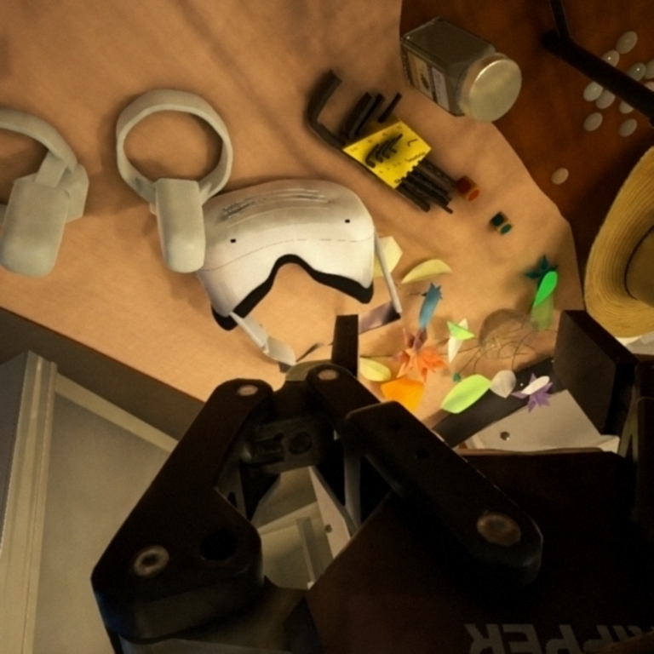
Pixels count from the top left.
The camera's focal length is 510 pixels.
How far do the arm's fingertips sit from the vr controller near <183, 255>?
approximately 24.3 centimeters
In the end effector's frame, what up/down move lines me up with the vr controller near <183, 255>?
down: 2.9 centimeters
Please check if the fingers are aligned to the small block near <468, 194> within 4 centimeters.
no
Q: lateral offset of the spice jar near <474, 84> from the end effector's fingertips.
right: 5.0 centimeters
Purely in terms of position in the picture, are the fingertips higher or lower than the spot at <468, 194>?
lower
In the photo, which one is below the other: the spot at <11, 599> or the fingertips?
the spot at <11, 599>
